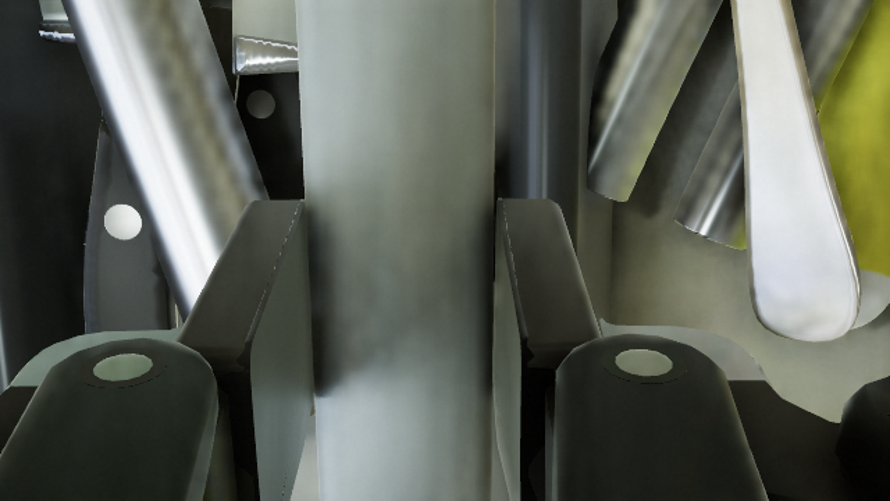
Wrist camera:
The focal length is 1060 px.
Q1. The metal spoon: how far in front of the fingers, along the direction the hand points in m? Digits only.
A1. 0.072

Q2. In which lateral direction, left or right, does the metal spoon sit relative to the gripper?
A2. right

